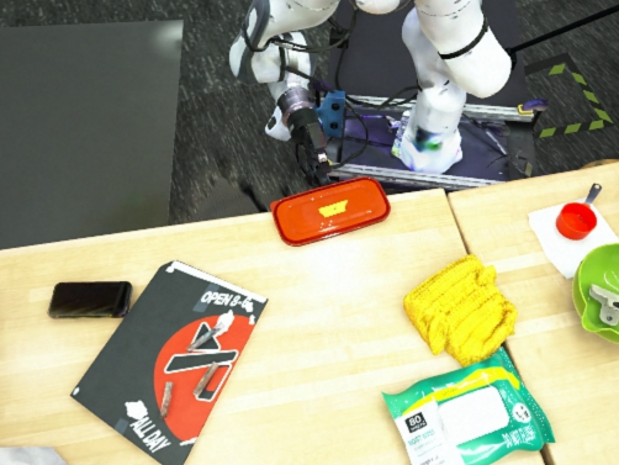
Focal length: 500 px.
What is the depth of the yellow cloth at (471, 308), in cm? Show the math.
Physical size ≈ 17.1 cm
Edges: (421, 339), (500, 291)
Size in pixels = √((500 − 421)² + (339 − 291)²) = 92 px
Distance = focal length × physical size ÷ size in pixels = 500 × 17.1 ÷ 92 = 92.9 cm
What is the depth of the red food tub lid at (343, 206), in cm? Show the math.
Physical size ≈ 23.9 cm
Edges: (276, 226), (385, 195)
Size in pixels = √((385 − 276)² + (226 − 195)²) = 113 px
Distance = focal length × physical size ÷ size in pixels = 500 × 23.9 ÷ 113 = 105.8 cm
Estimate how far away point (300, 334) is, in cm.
89.4
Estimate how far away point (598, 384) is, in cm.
87.3
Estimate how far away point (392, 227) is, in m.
1.019
